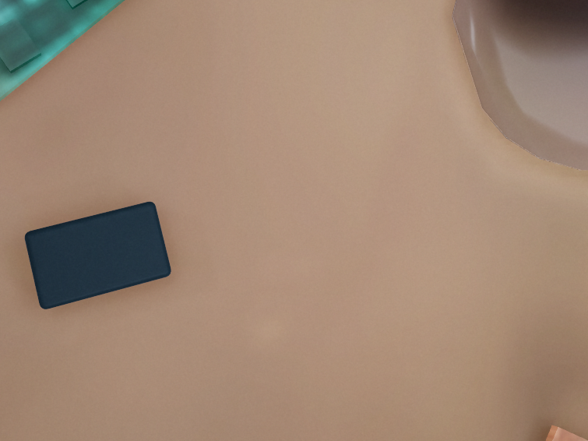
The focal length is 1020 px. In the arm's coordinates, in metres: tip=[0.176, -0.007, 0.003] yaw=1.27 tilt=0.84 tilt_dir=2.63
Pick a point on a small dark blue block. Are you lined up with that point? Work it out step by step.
Small dark blue block: at (114, 241)
Going straight down, the gripper lands at: (279, 284)
Gap right in the image: about -0.026 m
Gap up in the image: about 0.007 m
Image right, in the arm's axes = (cos(yaw), sin(yaw)) = (cos(1.27), sin(1.27)) = (0.296, 0.955)
Image up, in the arm's axes = (-sin(yaw), cos(yaw)) = (-0.955, 0.296)
Move = gap right * image right + gap up * image up = -0.026 * (0.296, 0.955) + 0.007 * (-0.955, 0.296) = (-0.014, -0.023) m
New position = tip + move = (0.176, -0.007) + (-0.014, -0.023) = (0.162, -0.030) m
Distance to move = sqrt((-0.014)^2 + (-0.023)^2) = 0.027 m
Lined up (within 0.02 m)? 0.027 >= 0.02, so no
